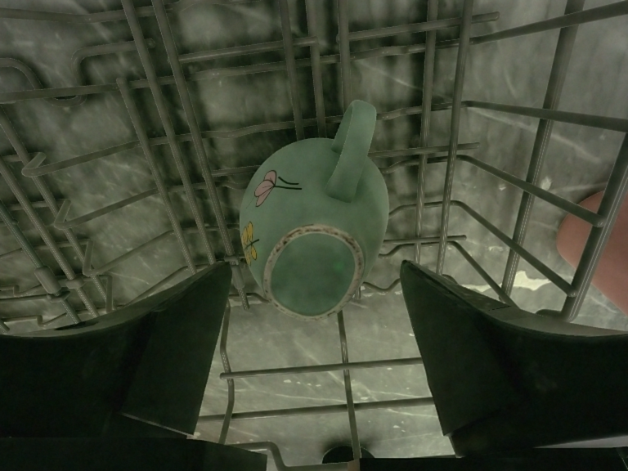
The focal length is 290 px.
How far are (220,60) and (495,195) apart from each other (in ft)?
0.616

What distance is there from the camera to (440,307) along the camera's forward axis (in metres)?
0.104

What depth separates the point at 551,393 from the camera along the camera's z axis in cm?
6.0

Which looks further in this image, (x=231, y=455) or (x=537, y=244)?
(x=537, y=244)

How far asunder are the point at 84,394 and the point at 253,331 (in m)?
0.191

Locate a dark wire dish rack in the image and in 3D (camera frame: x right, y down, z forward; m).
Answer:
(555,86), at (0.088, -0.054, 0.106)

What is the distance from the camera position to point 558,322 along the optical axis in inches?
2.83

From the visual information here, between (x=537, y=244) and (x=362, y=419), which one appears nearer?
(x=537, y=244)

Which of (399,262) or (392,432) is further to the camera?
(392,432)

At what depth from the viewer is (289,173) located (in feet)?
0.437

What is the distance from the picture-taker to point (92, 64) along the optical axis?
153mm

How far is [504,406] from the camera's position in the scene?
7.2 centimetres

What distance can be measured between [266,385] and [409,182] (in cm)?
23.0

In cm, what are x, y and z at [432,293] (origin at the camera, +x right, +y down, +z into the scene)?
(4.5, 2.2, 11.0)

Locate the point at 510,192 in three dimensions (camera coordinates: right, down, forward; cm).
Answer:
(13.2, -2.9, 19.5)

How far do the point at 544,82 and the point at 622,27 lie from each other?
0.135 ft

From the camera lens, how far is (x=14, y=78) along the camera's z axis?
15.4 cm

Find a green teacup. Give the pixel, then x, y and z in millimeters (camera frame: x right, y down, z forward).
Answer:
(321, 194), at (3, -17, 122)

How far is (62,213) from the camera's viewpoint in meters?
0.157
